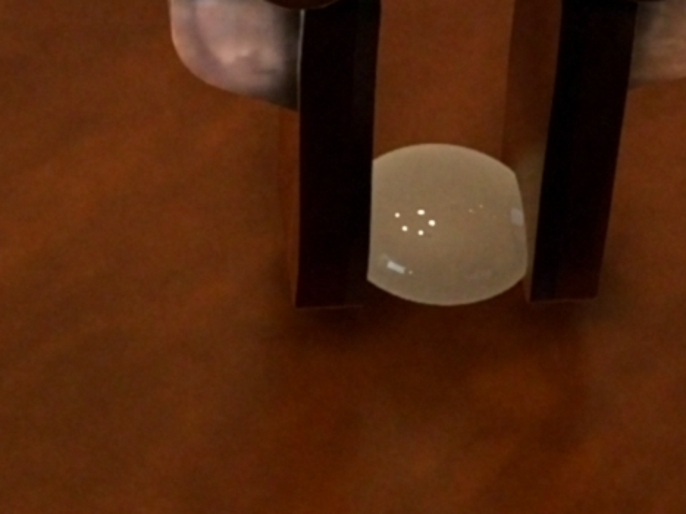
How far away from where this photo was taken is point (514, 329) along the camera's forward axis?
0.352 m

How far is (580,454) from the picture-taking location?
0.338 meters

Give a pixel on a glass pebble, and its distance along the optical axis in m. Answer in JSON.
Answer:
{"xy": [475, 228], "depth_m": 0.344}

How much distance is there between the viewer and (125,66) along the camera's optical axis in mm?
382

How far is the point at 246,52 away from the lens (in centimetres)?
32.7

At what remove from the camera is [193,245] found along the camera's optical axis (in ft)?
1.179

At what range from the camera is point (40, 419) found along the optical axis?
1.110 ft

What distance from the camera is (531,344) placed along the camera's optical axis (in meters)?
0.350

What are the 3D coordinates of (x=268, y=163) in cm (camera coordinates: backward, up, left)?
(-37.0, 1.0, 0.8)

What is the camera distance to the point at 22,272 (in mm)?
355

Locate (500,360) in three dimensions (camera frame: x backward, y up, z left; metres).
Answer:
(-0.348, -0.010, -0.015)
